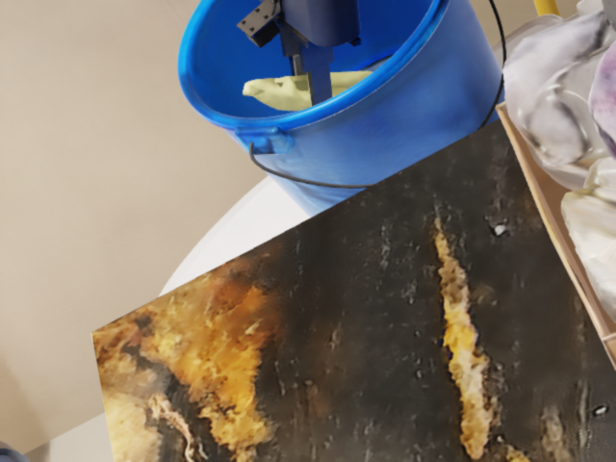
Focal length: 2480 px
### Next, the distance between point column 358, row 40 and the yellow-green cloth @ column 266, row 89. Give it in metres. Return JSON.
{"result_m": 0.11}

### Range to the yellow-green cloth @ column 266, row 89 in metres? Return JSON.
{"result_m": 2.16}

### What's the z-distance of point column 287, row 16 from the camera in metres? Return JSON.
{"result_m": 2.12}

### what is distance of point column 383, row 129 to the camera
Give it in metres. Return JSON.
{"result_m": 2.09}

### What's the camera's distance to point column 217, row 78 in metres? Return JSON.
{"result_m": 2.22}

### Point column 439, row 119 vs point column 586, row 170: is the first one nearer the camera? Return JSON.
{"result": false}

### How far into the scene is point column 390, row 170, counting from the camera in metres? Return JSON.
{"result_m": 2.12}

